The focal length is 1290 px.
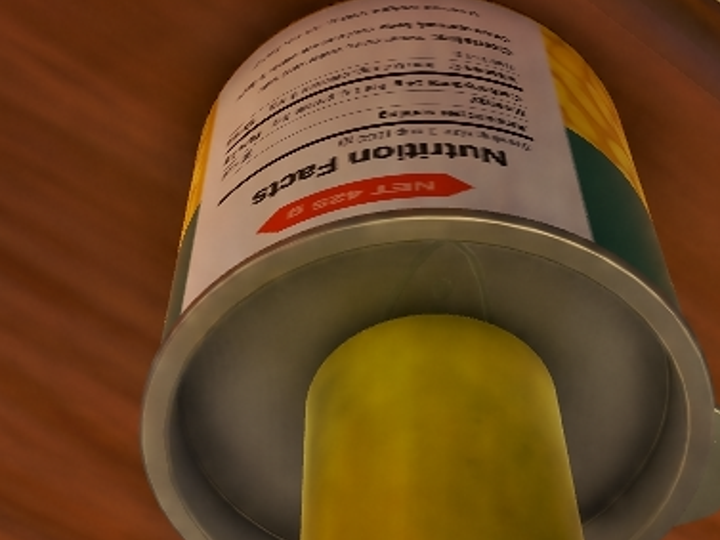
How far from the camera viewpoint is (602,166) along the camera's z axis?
15.2 centimetres

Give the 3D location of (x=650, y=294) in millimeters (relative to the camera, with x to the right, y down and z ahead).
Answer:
(30, 3, 134)

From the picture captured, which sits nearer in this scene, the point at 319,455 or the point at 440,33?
the point at 319,455

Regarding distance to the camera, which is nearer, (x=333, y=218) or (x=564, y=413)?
(x=333, y=218)

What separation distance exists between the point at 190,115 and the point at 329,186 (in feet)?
0.178

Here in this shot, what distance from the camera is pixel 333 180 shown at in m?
0.139

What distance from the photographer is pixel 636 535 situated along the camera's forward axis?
156 millimetres

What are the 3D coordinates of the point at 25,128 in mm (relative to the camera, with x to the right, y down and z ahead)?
(-48, -20, 188)

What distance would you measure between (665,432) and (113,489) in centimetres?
11.3

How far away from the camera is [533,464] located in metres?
0.129

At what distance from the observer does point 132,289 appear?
205mm

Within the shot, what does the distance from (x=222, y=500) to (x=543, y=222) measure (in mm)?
58

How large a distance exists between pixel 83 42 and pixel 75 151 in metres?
0.018

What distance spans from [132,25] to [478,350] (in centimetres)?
7.2

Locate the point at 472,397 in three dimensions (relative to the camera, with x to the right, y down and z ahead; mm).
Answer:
(12, 13, 133)

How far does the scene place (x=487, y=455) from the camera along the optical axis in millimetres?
126

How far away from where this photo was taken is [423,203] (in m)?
0.132

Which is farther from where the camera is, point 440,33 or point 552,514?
point 440,33

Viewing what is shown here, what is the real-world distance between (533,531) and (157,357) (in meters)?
0.045

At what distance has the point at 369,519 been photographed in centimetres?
12.1

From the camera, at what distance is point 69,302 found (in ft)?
0.677
